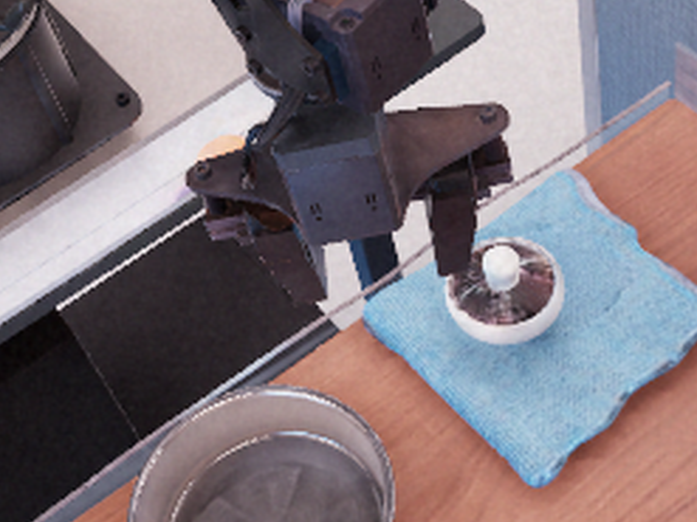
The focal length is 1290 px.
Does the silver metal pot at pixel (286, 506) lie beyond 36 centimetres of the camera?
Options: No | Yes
Yes
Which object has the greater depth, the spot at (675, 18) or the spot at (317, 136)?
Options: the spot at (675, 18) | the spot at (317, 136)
the spot at (675, 18)
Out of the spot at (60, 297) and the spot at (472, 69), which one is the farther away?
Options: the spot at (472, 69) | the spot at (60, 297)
the spot at (472, 69)
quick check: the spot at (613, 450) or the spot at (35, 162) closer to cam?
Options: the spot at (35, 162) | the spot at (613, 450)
the spot at (613, 450)
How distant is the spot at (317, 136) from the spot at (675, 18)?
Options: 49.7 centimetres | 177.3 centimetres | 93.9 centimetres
49.7 centimetres
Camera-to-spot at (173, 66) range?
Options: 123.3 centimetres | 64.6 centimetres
64.6 centimetres
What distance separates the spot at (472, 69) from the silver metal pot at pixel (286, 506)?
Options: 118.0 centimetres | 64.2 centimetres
118.0 centimetres
